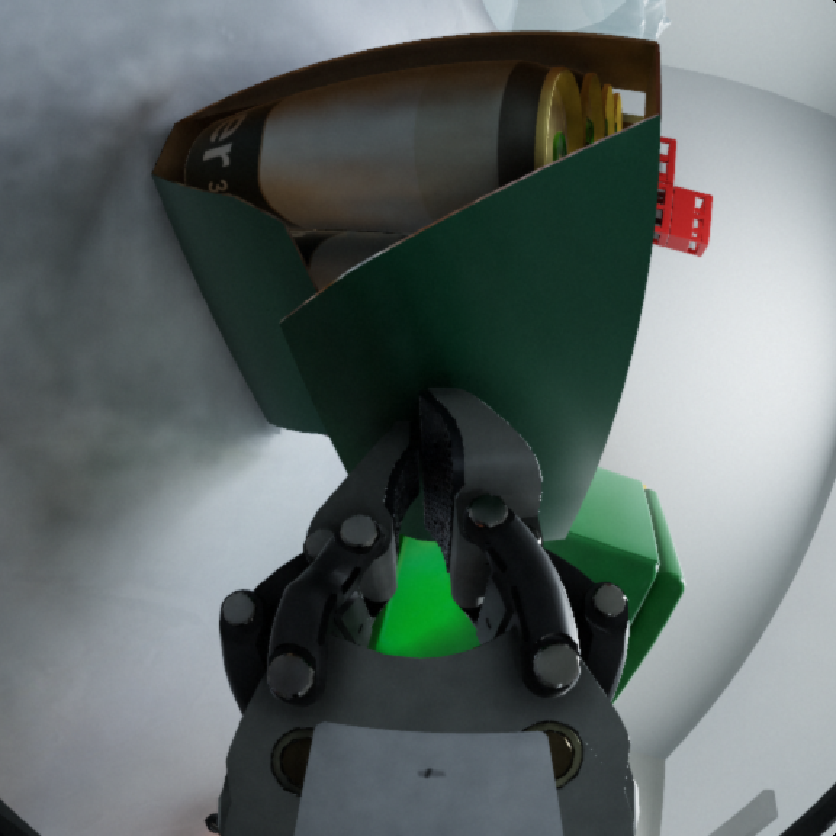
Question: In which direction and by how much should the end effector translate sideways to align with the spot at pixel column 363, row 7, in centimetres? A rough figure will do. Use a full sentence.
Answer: In the left-right direction, the spot at pixel column 363, row 7 is displaced from the claw by 3 cm to the left.

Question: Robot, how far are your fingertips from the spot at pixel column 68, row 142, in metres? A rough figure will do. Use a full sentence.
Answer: The spot at pixel column 68, row 142 sits 0.17 m from the gripper's fingertips.

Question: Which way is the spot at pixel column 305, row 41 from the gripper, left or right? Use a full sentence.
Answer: Compared with the jaws, the spot at pixel column 305, row 41 is off to the left.

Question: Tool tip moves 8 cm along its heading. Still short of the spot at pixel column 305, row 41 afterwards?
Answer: Yes

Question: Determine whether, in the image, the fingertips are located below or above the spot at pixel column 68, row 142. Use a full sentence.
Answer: The fingertips appear below the spot at pixel column 68, row 142 in the image.

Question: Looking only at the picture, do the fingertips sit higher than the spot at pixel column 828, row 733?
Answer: Yes.

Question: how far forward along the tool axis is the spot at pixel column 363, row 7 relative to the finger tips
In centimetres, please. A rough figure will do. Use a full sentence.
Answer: The remaining forward travel before the fingers are even with the spot at pixel column 363, row 7 is 22 cm.

